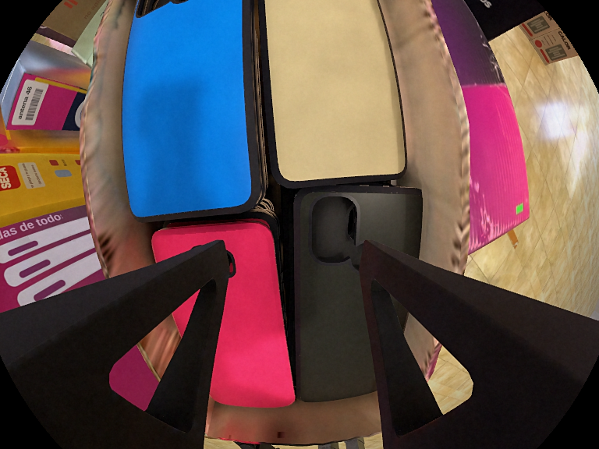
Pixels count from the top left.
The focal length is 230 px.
What's the depth of the spot at pixel (471,302) in this frame?
around 25 mm

Checking: how far is the spot at pixel (253,363) from the spot at pixel (62,178)?
around 560 mm

How far is the spot at pixel (449,130) from me, looking through this camera?
around 77 mm

The spot at pixel (253,363): how much farther than the spot at pixel (326,93)?
around 33 mm

